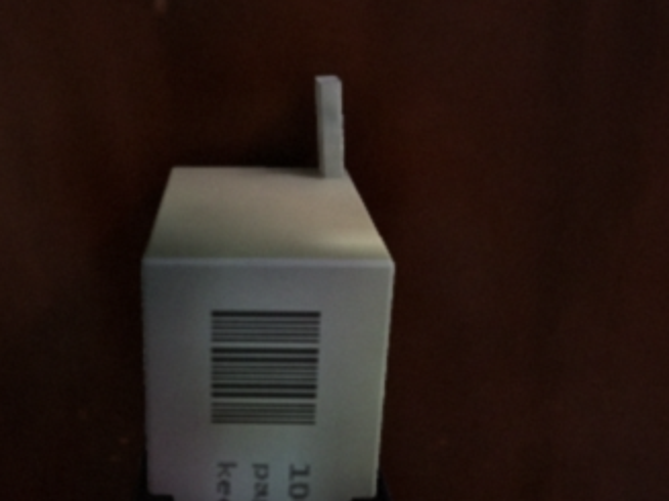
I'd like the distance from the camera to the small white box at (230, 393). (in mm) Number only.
122

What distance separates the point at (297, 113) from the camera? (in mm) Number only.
168

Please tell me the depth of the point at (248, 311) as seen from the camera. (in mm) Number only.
118

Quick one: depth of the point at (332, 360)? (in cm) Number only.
12.2

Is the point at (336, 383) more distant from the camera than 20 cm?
no

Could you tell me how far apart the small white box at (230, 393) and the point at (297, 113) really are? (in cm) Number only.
6.9

